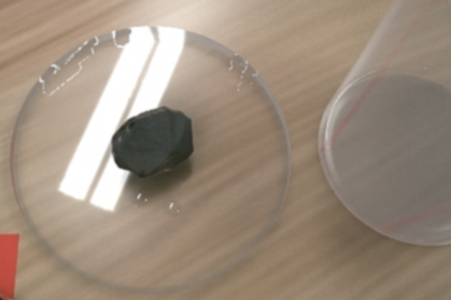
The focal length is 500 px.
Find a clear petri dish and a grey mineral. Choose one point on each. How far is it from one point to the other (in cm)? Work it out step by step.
Clear petri dish: pixel (220, 214), depth ≈ 16.0 cm
Grey mineral: pixel (145, 151), depth ≈ 15.4 cm
Offset in the image plane ≈ 3.1 cm
Depth offset = 16.0 - 15.4 = 0.6 cm
Distance = √(offset in the image plane² + depth offset²) = √(3.1² + 0.6²) = 3.2 cm
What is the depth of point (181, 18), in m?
0.189
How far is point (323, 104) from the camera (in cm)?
17.5
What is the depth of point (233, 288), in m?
0.153
